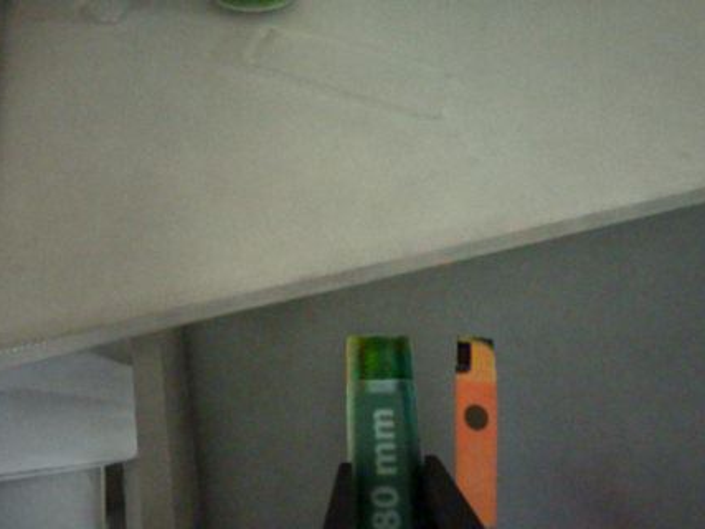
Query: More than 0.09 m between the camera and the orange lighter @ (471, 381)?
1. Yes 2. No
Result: 1
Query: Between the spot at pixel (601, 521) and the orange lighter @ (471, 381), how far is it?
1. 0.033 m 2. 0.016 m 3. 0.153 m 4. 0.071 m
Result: 4
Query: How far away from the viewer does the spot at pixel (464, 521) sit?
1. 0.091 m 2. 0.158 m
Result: 1
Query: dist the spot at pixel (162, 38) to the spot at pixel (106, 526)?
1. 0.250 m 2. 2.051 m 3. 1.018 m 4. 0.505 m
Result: 3
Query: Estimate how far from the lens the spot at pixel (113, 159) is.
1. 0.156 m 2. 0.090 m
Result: 1
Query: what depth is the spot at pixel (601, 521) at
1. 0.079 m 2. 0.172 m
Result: 2
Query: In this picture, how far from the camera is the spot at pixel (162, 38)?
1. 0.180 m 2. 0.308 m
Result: 1
